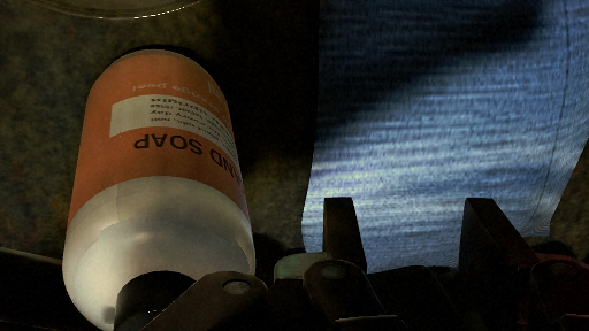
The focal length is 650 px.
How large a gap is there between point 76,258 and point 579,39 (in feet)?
0.85

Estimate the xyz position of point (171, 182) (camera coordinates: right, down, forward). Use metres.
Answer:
(-0.039, 0.005, 0.211)

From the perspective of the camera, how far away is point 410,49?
314 millimetres

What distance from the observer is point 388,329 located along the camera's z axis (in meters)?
0.10

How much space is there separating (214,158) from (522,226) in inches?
8.89

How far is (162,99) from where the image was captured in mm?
252

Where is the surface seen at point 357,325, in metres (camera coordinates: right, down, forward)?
(0.010, 0.025, 0.100)

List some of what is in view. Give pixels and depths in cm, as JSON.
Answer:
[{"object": "hand soap bottle", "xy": [182, 207], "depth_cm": 20.4}]

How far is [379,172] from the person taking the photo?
353 mm

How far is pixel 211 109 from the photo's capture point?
0.872 feet

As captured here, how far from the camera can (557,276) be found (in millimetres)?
123

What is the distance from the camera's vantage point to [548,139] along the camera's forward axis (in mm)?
354

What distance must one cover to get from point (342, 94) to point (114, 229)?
15.5 centimetres

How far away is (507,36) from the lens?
31.8 centimetres

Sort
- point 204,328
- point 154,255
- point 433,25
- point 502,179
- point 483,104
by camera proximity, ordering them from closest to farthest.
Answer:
point 204,328, point 154,255, point 433,25, point 483,104, point 502,179

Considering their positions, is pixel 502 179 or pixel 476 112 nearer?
pixel 476 112

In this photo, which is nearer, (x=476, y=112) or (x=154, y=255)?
(x=154, y=255)

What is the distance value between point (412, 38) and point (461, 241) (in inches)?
6.42
